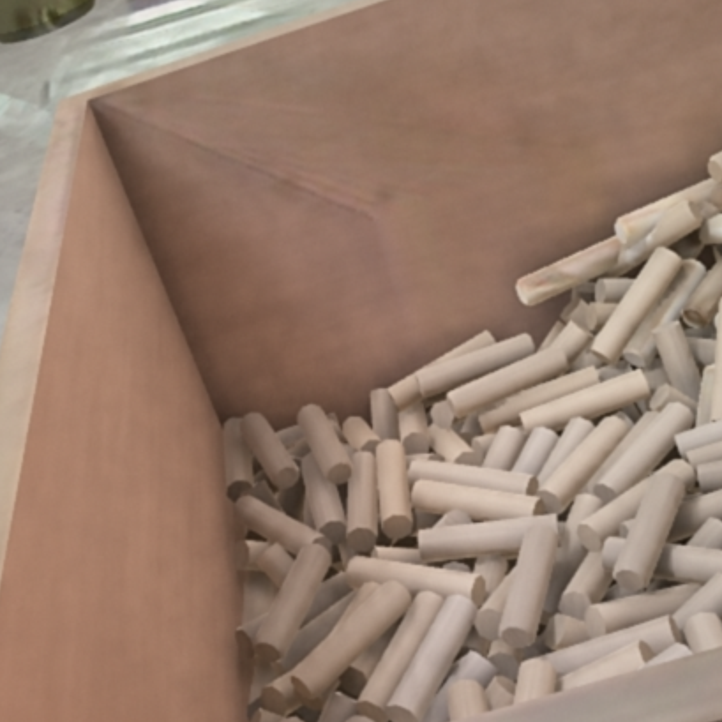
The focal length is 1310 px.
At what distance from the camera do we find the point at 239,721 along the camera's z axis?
345mm

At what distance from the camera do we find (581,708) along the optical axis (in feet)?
0.488

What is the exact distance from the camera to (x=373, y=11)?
1.330 ft

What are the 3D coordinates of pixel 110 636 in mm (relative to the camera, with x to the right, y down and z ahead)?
(-49, 54, 251)

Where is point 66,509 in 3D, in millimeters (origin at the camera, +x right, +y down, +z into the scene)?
(-57, 28, 249)

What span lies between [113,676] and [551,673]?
12.7 cm

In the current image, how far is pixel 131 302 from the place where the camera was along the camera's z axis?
14.83 inches

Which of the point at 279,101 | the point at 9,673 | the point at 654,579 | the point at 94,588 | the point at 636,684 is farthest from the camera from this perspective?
the point at 279,101

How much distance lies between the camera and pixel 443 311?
45.9cm

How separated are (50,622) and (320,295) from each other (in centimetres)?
24.4

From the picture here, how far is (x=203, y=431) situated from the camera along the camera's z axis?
43.1cm

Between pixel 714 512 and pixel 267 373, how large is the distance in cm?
16.5

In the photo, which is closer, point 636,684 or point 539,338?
point 636,684

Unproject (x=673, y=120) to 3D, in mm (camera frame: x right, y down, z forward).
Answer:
(101, -78, 435)

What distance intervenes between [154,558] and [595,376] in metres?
0.177

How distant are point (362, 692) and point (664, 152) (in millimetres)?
209

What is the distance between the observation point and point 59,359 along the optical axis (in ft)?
0.913

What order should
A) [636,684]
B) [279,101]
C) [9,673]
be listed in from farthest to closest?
1. [279,101]
2. [9,673]
3. [636,684]

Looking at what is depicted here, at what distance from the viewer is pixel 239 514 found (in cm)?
42.2

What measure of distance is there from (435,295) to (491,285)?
0.020 meters

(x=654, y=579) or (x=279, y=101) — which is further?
(x=279, y=101)

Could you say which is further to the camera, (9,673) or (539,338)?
(539,338)

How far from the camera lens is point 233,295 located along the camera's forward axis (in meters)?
0.446
